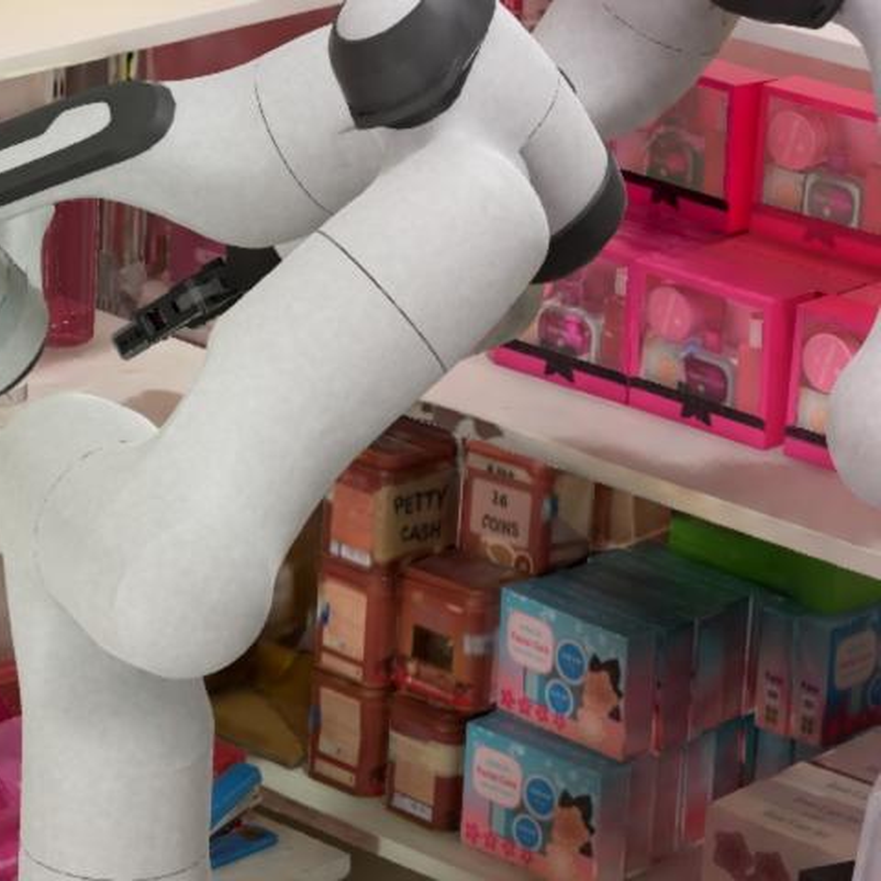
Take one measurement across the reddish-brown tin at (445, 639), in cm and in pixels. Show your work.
True span ≈ 11.9 cm
Opposite edges: (429, 699), (469, 556)
Apparent span = √((469 − 429)² + (699 − 556)²) = 148 px
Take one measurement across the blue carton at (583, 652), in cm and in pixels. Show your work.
True span ≈ 10.9 cm
Opposite edges: (552, 730), (602, 605)
Apparent span = √((602 − 552)² + (730 − 605)²) = 135 px
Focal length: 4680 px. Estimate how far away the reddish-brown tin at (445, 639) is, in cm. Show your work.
Distance from the camera = focal length × true span ÷ apparent span = 4680 × 11.9 ÷ 148 = 376.3 cm
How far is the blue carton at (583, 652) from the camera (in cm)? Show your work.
Distance from the camera = focal length × true span ÷ apparent span = 4680 × 10.9 ÷ 135 = 377.9 cm
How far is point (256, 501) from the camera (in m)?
2.574
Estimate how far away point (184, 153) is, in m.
2.812
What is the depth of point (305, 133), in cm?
279.4
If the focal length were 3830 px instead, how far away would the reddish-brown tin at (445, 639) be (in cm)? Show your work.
Distance from the camera = focal length × true span ÷ apparent span = 3830 × 11.9 ÷ 148 = 308.0 cm
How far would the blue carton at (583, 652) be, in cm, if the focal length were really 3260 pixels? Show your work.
Distance from the camera = focal length × true span ÷ apparent span = 3260 × 10.9 ÷ 135 = 263.2 cm
